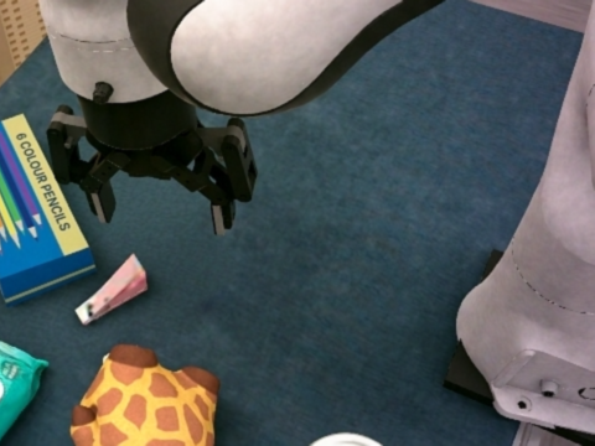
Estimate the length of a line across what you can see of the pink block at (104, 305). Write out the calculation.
Actual size ~ 8.6 cm
Edge pixels: (83, 326), (143, 268)
Size in the image = sqrt((143 - 83)**2 + (326 - 268)**2) = 83 px
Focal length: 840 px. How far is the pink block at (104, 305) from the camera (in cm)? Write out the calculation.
Distance = focal length * actual size / size in the image = 840 * 8.6 / 83 = 87.0 cm
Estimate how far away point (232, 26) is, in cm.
34.1
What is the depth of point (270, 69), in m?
0.354
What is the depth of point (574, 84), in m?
0.625
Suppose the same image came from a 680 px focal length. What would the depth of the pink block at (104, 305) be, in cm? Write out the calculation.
Distance = focal length * actual size / size in the image = 680 * 8.6 / 83 = 70.5 cm
